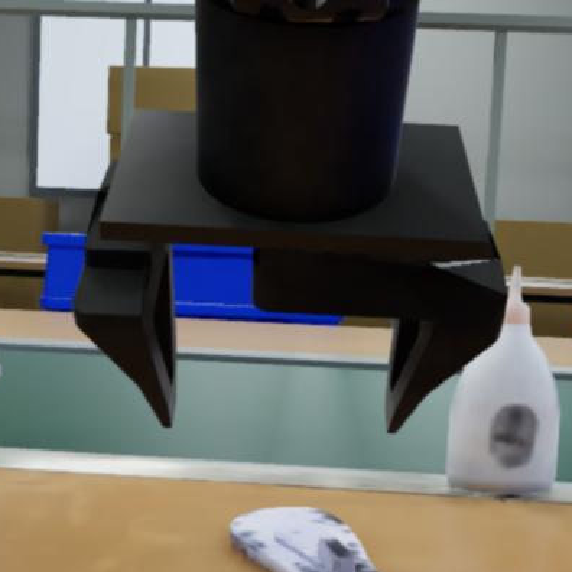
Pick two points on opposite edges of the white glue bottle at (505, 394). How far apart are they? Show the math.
Actual size ≈ 8.1 cm
Edges: (499, 493), (511, 323)
Size in the image = √((511 − 499)² + (493 − 323)²) = 170 px
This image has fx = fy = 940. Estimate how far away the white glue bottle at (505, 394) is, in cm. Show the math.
Depth = focal length × actual size / size in the image = 940 × 8.1 / 170 = 44.8 cm
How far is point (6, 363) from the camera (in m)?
0.840
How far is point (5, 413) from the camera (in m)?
0.613
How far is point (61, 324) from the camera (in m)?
1.165
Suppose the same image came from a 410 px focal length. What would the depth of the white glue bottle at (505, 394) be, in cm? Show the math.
Depth = focal length × actual size / size in the image = 410 × 8.1 / 170 = 19.5 cm
